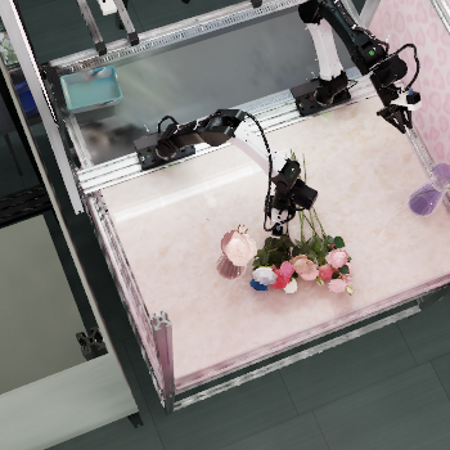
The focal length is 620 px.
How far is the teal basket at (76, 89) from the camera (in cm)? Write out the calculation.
Physical size ≈ 19.7 cm
Edge pixels: (64, 95), (119, 83)
Apparent size = sqrt((119 - 64)^2 + (95 - 83)^2) = 56 px
Distance = focal length * physical size / apparent size = 620 * 19.7 / 56 = 218.1 cm
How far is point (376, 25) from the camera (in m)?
2.346
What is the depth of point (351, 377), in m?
2.805
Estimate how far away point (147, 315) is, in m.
2.052
